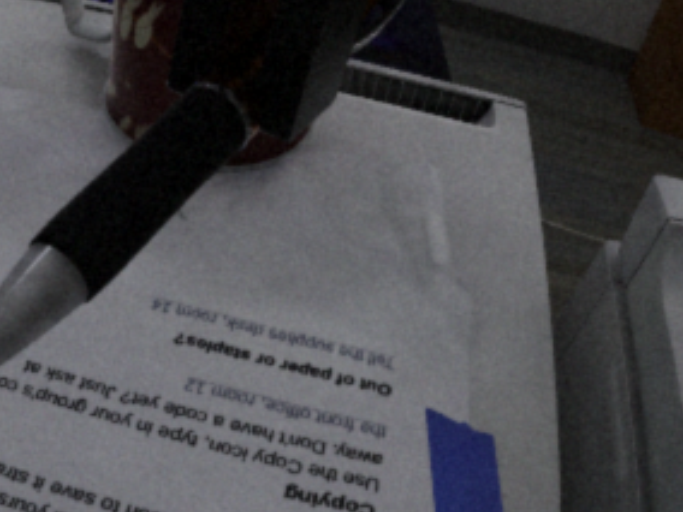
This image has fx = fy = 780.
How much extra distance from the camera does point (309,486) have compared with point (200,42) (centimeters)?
10
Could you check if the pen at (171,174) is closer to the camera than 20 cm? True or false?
True.
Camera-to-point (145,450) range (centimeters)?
21
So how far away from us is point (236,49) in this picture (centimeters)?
12
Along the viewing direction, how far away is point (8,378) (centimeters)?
21
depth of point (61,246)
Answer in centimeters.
8
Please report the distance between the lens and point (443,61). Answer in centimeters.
87
